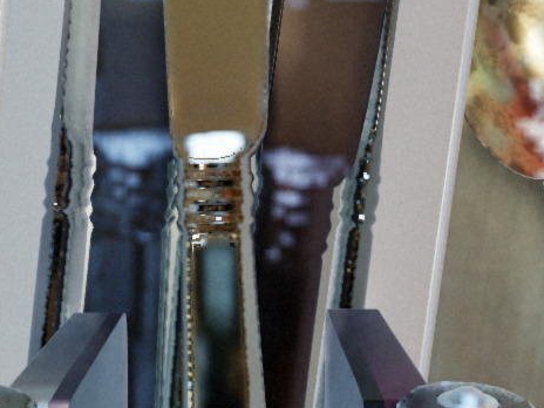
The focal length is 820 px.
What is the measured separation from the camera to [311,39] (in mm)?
155

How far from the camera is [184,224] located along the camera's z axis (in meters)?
0.150

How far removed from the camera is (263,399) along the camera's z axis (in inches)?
6.00

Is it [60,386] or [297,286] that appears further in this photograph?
[297,286]

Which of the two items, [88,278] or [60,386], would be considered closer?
[60,386]

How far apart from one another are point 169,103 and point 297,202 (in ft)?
0.098

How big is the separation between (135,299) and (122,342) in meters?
0.046

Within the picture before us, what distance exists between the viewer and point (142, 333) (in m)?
0.156

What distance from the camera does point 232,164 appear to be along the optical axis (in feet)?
0.488

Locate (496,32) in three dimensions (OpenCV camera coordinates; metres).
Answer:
(0.047, -0.036, 0.174)

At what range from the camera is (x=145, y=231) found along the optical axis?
0.155 m

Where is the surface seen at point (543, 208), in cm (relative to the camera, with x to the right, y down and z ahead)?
(5.9, 0.1, 18.1)

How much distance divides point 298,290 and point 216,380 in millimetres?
23

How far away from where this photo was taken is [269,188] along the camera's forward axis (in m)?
0.156

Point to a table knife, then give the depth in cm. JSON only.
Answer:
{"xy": [361, 206], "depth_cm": 16.0}

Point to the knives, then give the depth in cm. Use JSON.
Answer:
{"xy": [205, 133], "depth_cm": 15.0}

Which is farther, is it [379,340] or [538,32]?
[538,32]

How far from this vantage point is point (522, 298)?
0.598 ft
